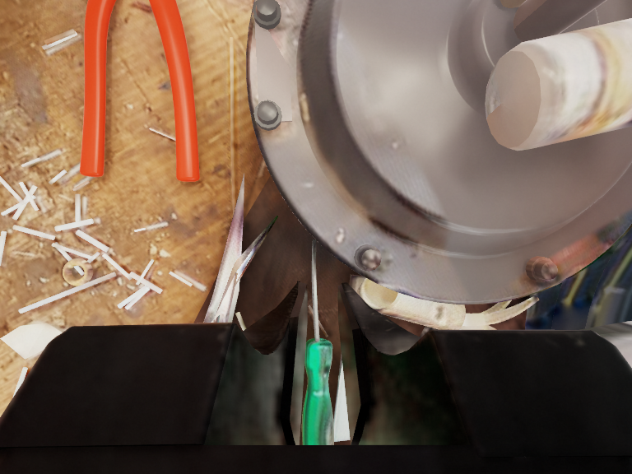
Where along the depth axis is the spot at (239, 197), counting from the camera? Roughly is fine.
0.15 m
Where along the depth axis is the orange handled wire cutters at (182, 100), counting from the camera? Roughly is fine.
0.15 m
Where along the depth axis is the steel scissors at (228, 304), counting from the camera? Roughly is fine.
0.16 m
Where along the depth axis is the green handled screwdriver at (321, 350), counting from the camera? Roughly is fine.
0.16 m
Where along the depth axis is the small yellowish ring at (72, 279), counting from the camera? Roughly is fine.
0.16 m
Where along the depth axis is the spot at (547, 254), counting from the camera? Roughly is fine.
0.13 m
